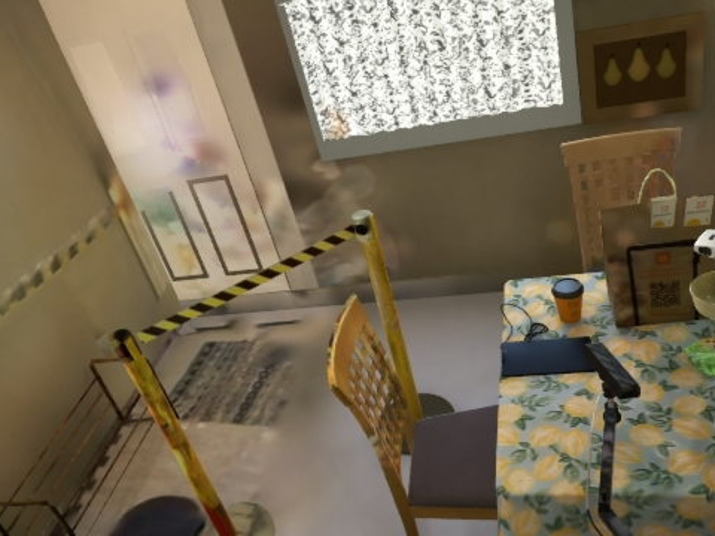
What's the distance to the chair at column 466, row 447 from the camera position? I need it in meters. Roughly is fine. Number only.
2.2
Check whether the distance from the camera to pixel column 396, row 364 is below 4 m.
Yep
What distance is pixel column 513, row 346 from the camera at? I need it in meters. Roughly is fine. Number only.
2.1
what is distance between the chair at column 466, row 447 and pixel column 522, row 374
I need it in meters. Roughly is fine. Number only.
0.4
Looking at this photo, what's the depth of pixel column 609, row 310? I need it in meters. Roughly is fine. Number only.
2.1
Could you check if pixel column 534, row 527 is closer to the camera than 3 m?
Yep
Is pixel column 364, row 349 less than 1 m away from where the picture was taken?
Nope
